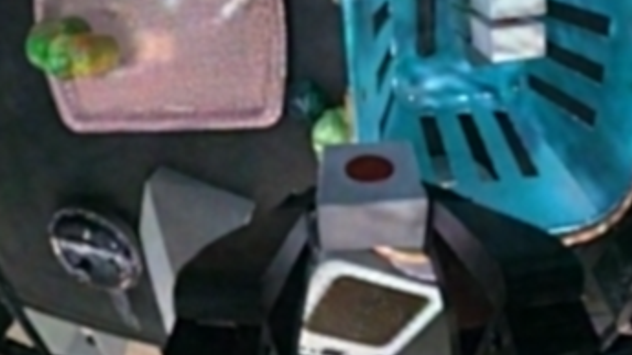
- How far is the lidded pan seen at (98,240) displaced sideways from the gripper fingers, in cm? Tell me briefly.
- Something like 26.0cm to the left.
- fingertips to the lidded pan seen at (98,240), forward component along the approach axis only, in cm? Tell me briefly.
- The lidded pan seen at (98,240): 13.3cm.
